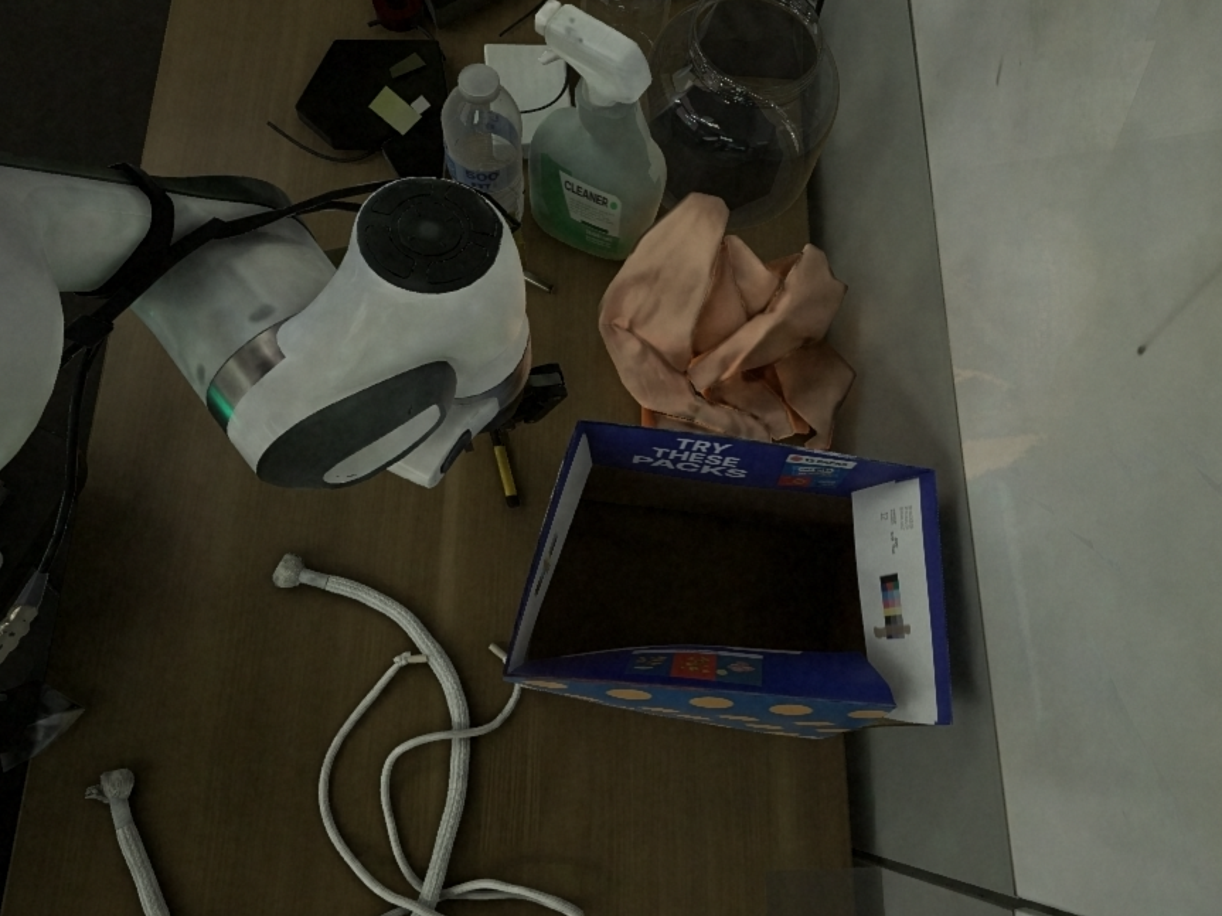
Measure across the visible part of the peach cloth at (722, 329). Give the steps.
Physical size ≈ 22.8 cm
Edge pixels: (616, 275), (847, 393)
Apparent size = √((847 − 616)² + (393 − 275)²) = 259 px
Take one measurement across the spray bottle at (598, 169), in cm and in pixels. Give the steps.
Physical size ≈ 11.9 cm
Edge pixels: (531, 142), (662, 196)
Apparent size = √((662 − 531)² + (196 − 142)²) = 142 px
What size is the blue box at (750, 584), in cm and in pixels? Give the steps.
Physical size ≈ 26.1 cm
Edge pixels: (535, 551), (945, 614)
Apparent size = √((945 − 535)² + (614 − 551)²) = 415 px
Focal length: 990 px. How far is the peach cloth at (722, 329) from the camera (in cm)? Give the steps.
Depth = focal length × physical size ÷ apparent size = 990 × 22.8 ÷ 259 = 87.2 cm
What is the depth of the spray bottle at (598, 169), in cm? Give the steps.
Depth = focal length × physical size ÷ apparent size = 990 × 11.9 ÷ 142 = 83.0 cm
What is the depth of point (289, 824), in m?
0.729
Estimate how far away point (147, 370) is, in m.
0.833
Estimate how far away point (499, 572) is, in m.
0.815
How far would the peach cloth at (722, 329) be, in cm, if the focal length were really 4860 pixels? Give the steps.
Depth = focal length × physical size ÷ apparent size = 4860 × 22.8 ÷ 259 = 427.8 cm
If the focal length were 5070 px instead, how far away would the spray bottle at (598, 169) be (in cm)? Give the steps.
Depth = focal length × physical size ÷ apparent size = 5070 × 11.9 ÷ 142 = 424.9 cm
